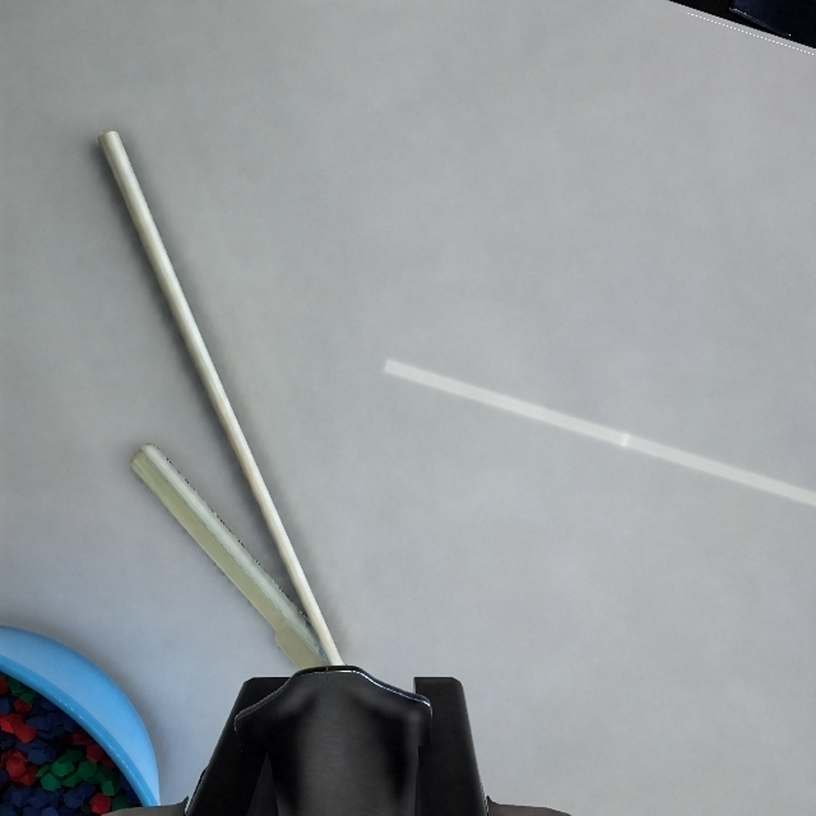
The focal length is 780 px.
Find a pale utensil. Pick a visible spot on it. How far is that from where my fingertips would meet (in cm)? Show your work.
Where the fingertips would meet: pixel (353, 740), depth ≈ 11.2 cm
Pale utensil: pixel (157, 480), depth ≈ 27.6 cm
Ahead = object depth - fingertip depth = 27.6 - 11.2 = 16.4 cm
Right of the fingertips ≈ -8.1 cm
Down from the fingertips ≈ -2.2 cm
Distance = sqrt(ahead^2 + right^2 + down^2) = sqrt(16.4^2 + (-8.1)^2 + (-2.2)^2) = 18.4 cm
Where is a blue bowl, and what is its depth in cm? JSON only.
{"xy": [102, 718], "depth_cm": 23.5}
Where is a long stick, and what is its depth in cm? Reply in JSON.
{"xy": [254, 481], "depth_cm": 27.3}
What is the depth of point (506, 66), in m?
0.263
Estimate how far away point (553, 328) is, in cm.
27.4
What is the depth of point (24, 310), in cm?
27.1
